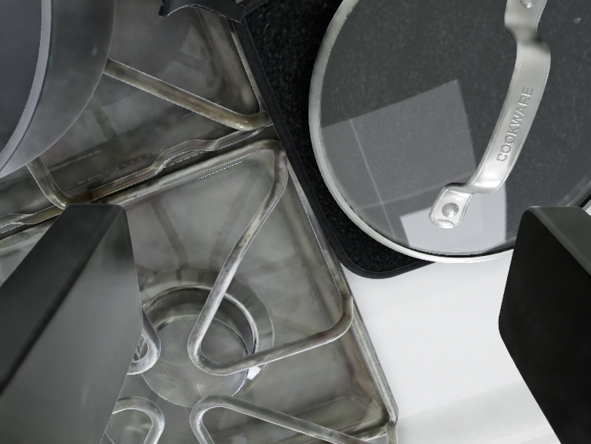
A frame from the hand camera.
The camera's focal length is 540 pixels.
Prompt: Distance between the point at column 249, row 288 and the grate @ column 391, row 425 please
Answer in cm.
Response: around 13.0 cm

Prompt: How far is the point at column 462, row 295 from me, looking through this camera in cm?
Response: around 32.7 cm

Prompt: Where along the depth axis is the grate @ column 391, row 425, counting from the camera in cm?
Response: around 35.2 cm

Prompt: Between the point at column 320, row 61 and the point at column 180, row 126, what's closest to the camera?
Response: the point at column 320, row 61

